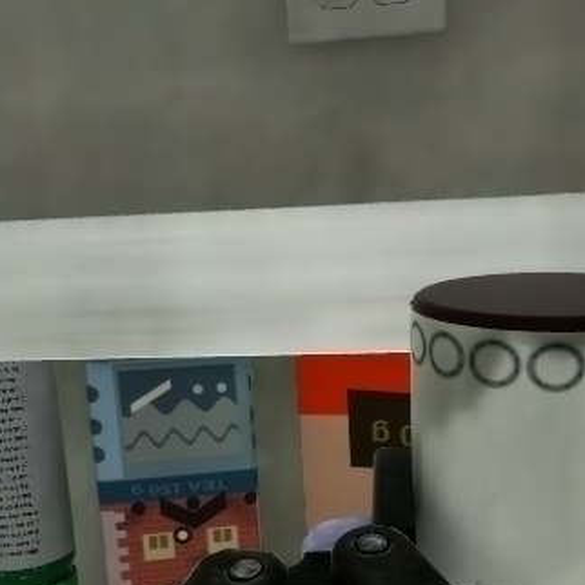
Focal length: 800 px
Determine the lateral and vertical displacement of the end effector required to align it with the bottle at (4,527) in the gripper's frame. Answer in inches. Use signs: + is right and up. -9.0, -5.7
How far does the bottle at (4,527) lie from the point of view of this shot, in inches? 17.3
